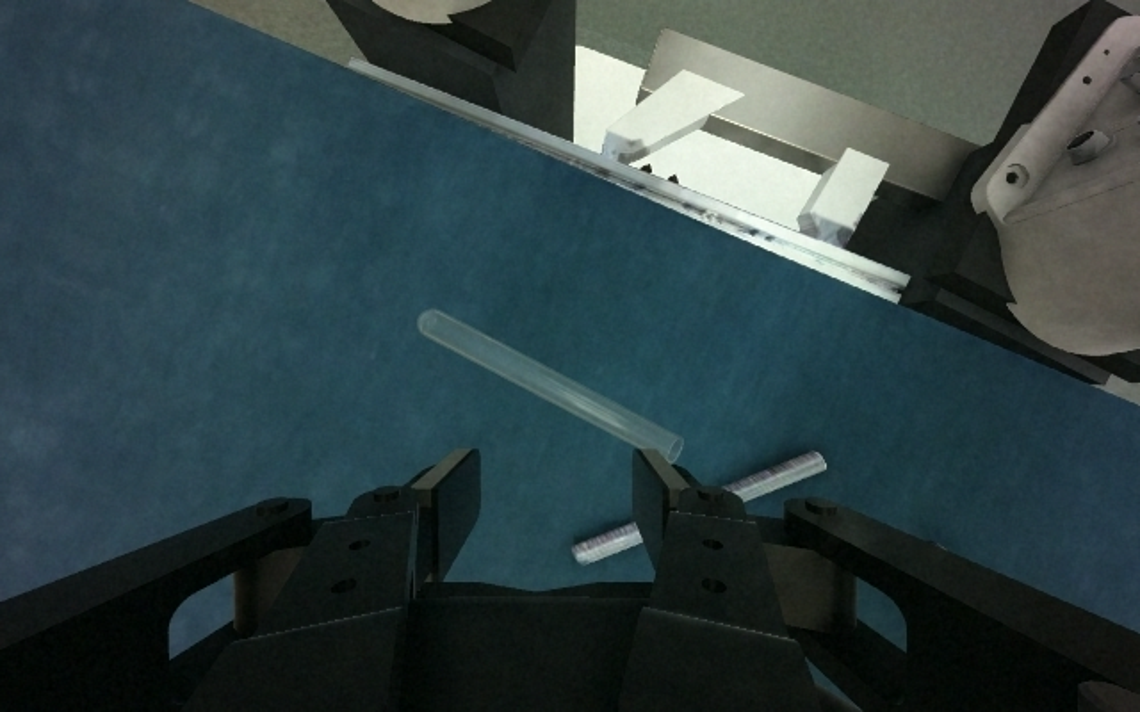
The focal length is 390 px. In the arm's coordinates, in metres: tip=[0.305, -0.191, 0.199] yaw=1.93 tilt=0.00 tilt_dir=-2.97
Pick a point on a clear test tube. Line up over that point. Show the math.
Clear test tube: pixel (553, 392)
Spot straight below the gripper: (563, 409)
Offset right in the picture ≈ -0.007 m
Offset up in the picture ≈ 0.013 m
Picture right, in the arm's axes = (cos(yaw), sin(yaw)) = (cos(1.93), sin(1.93)) = (-0.352, 0.936)
Picture up, in the arm's axes = (-sin(yaw), cos(yaw)) = (-0.936, -0.352)
Move = offset right × picture right + offset up × picture up = -0.007 × (-0.352, 0.936) + 0.013 × (-0.936, -0.352) = (-0.010, -0.011) m
Target = tip + move = (0.305, -0.191) + (-0.010, -0.011) = (0.295, -0.202) m
Distance to move = √((-0.010)² + (-0.011)²) = 0.015 m
Lined up already (within 0.02 m)? 0.015 < 0.02, so yes
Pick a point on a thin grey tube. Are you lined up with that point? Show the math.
Thin grey tube: pixel (806, 461)
Spot straight below the gripper: (563, 409)
Offset right in the picture ≈ 0.168 m
Offset up in the picture ≈ -0.037 m
Picture right, in the arm's axes = (cos(yaw), sin(yaw)) = (cos(1.93), sin(1.93)) = (-0.352, 0.936)
Picture up, in the arm's axes = (-sin(yaw), cos(yaw)) = (-0.936, -0.352)
Move = offset right × picture right + offset up × picture up = 0.168 × (-0.352, 0.936) + (-0.037) × (-0.936, -0.352) = (-0.025, 0.170) m
Target = tip + move = (0.305, -0.191) + (-0.025, 0.170) = (0.280, -0.021) m
Distance to move = √((-0.025)² + 0.170²) = 0.172 m
Lined up (within 0.02 m)? 0.172 ≥ 0.02, so no
